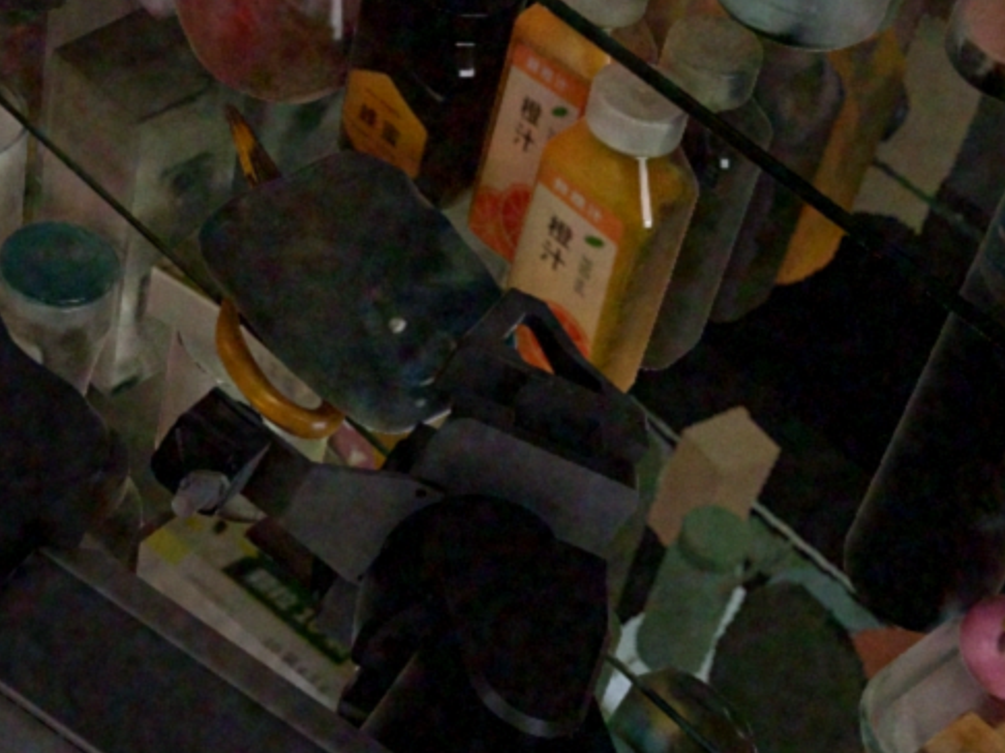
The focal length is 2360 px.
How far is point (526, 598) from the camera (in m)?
0.675
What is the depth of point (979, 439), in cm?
89.0
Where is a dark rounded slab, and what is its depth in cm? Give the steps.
Location: (383, 338)
Edge pixels: (277, 356), (444, 216)
Size in the image = √((444 − 277)² + (356 − 216)²) = 218 px
Real size ≈ 9.9 cm
Depth = focal length × real size / size in the image = 2360 × 9.9 / 218 = 107.2 cm
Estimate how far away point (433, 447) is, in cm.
71.3
